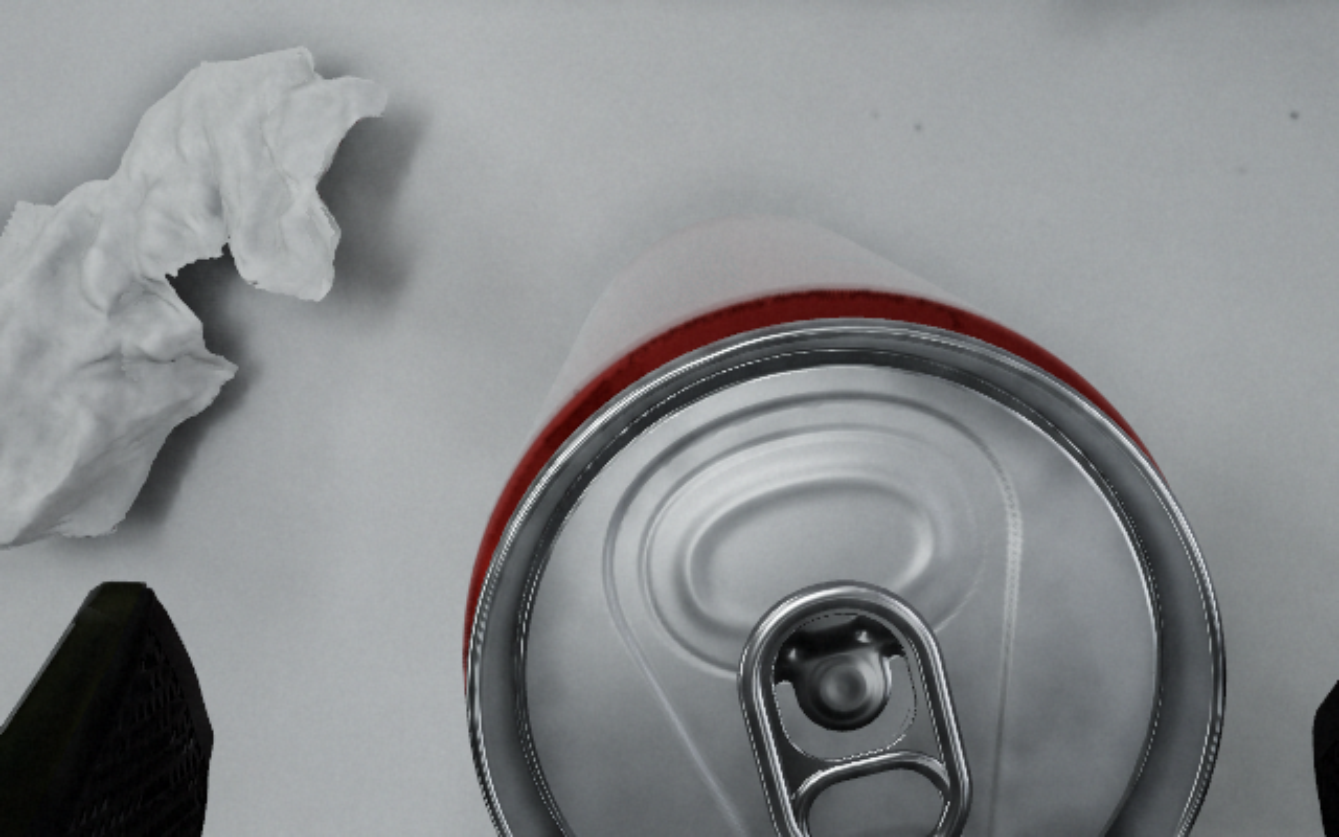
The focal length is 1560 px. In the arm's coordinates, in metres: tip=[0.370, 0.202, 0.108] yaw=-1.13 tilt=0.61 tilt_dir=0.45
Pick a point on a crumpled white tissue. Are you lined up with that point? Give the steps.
Crumpled white tissue: pixel (86, 260)
Going straight down, the gripper lands at: (722, 397)
Error right in the picture: about -0.095 m
Error up in the picture: about 0.023 m
Picture right, in the arm's axes = (cos(yaw), sin(yaw)) = (cos(-1.13), sin(-1.13)) = (0.427, -0.904)
Picture up, in the arm's axes = (-sin(yaw), cos(yaw)) = (0.904, 0.427)
Move = error right * picture right + error up * picture up = -0.095 * (0.427, -0.904) + 0.023 * (0.904, 0.427) = (-0.020, 0.096) m
New position = tip + move = (0.370, 0.202) + (-0.020, 0.096) = (0.350, 0.298) m
Distance to move = sqrt((-0.020)^2 + 0.096^2) = 0.098 m
Lined up (within 0.02 m)? 0.098 >= 0.02, so no
